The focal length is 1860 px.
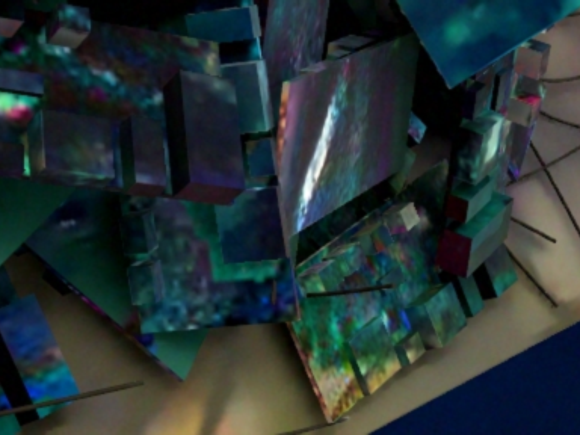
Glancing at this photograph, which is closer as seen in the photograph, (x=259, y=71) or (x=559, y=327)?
(x=259, y=71)

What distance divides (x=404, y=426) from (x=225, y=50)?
1.15 metres

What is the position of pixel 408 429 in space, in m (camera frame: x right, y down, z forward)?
(0.095, 0.170, 1.489)

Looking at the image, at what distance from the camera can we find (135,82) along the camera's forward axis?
333 millimetres

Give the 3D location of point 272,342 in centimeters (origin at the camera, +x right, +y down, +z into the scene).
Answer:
(-0.4, 2.7, 40.5)

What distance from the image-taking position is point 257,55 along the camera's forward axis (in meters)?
0.35

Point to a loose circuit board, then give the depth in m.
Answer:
(328, 114), 0.376 m

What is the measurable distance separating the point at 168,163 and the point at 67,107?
2.1cm

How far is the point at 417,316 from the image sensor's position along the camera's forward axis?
0.43 m

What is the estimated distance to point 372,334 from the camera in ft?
1.36

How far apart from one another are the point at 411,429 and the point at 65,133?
1.20 m

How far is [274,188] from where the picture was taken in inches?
14.03

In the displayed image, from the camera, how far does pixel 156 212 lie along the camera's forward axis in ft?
1.20

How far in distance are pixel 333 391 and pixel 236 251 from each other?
5.5 centimetres

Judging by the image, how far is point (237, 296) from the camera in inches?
14.36

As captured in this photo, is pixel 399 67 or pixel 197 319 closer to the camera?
pixel 197 319

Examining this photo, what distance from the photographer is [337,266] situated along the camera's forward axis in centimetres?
40.2

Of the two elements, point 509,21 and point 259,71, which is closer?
point 259,71
